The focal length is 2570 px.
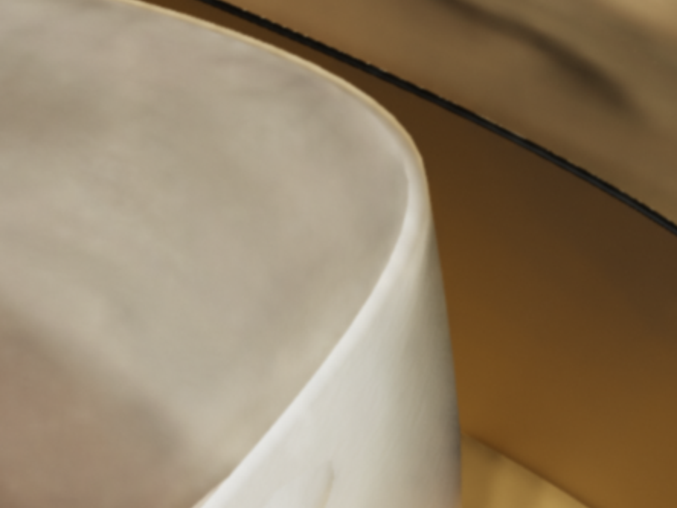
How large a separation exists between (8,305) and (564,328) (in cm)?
26.6

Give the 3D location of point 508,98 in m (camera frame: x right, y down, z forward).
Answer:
(0.078, -0.071, 1.180)

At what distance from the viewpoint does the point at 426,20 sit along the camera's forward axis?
1137 mm

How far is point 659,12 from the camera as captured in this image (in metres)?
1.016

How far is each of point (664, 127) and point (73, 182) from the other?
44.9 cm

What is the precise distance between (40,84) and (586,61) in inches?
16.64

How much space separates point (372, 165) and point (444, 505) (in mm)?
180

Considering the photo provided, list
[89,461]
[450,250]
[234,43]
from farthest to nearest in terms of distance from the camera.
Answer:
1. [450,250]
2. [89,461]
3. [234,43]

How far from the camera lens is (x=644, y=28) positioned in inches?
40.80

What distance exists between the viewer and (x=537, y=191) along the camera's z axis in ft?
2.728

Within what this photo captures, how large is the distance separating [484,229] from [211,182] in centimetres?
19.7

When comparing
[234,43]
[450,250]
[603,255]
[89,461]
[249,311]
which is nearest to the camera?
[234,43]

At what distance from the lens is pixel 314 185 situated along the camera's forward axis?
2.337ft

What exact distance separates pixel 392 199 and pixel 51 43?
105mm

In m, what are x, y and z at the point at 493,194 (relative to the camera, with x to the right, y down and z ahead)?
(0.052, -0.020, 0.860)

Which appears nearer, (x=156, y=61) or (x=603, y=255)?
(x=156, y=61)

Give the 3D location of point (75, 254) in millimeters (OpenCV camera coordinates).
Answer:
(-77, 0, 750)

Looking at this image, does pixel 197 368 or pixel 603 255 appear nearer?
pixel 197 368

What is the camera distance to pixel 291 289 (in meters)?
0.731

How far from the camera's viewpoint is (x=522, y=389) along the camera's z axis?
3.553 feet

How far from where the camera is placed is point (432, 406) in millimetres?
768

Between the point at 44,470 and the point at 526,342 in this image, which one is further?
the point at 526,342

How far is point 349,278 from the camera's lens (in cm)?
71.4
